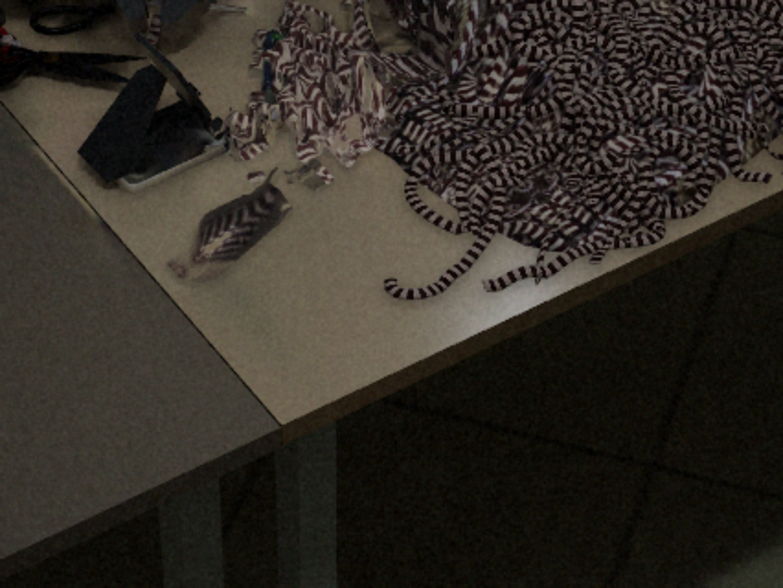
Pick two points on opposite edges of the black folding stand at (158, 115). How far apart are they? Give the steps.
Real size ~ 12.1 cm
Opposite edges: (99, 175), (191, 83)
Size in pixels = sqrt((191 - 99)**2 + (175 - 83)**2) = 130 px
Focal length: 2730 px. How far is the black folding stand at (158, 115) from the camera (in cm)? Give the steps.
Distance = focal length * real size / size in pixels = 2730 * 12.1 / 130 = 254.1 cm
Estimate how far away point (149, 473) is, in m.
2.275
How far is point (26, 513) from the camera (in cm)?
223.9
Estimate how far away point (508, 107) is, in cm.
257.6
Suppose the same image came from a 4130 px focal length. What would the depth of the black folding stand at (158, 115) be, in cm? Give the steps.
Distance = focal length * real size / size in pixels = 4130 * 12.1 / 130 = 384.4 cm
